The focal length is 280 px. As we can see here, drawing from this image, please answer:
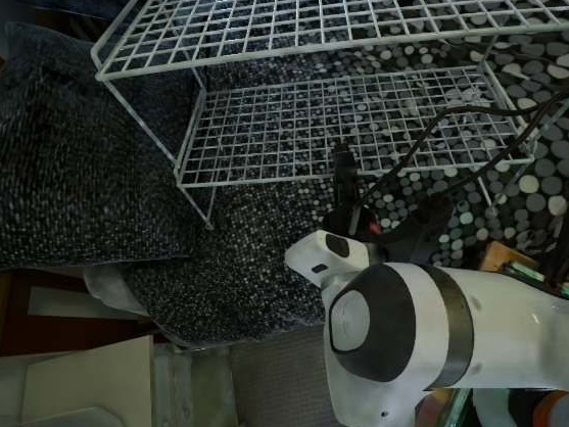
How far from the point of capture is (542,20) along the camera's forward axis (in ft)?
2.513

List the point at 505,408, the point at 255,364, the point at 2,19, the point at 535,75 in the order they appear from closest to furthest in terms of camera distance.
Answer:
the point at 505,408, the point at 535,75, the point at 2,19, the point at 255,364

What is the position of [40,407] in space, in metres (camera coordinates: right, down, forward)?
(-0.542, 0.431, 0.650)

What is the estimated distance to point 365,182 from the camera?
2.221 ft

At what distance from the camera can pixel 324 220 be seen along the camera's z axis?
37.9 centimetres

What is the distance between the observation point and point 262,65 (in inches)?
33.37

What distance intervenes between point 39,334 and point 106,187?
32.6 cm

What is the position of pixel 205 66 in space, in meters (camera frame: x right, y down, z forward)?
(-0.173, -0.325, 0.643)

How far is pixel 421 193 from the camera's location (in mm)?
639

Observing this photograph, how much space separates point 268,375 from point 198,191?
35.51 inches

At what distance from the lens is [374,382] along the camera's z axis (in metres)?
0.216

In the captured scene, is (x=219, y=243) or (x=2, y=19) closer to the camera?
(x=219, y=243)

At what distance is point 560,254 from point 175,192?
0.794 m

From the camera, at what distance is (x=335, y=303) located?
257mm

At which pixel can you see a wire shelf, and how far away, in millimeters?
(179, 182), 480 millimeters

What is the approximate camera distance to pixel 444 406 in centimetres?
50.7

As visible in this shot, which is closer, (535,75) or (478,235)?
(478,235)

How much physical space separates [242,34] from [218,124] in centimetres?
31.1
